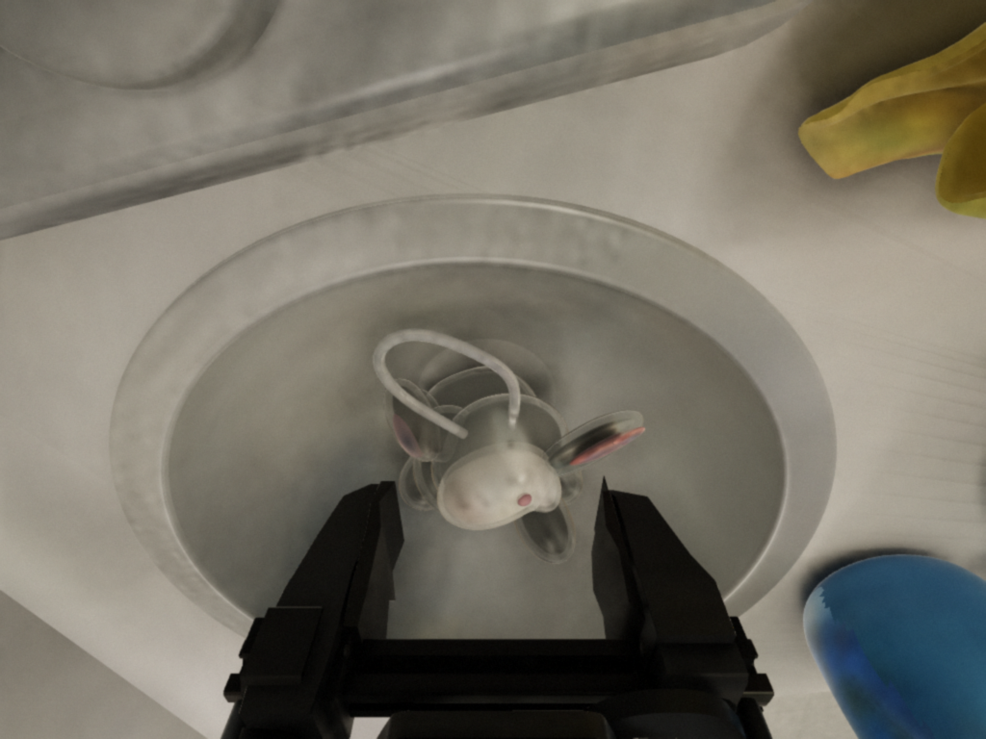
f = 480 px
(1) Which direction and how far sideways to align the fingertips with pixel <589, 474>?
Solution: right 3.4 centimeters
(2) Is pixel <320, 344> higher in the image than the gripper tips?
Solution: yes
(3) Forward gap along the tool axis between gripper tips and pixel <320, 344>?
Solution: about 2.3 centimeters
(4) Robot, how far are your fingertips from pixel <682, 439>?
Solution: about 5.9 centimeters
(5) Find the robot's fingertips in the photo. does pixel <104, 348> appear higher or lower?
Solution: higher
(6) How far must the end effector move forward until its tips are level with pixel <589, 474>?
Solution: about 3.5 centimeters
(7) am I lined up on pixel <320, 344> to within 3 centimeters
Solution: no
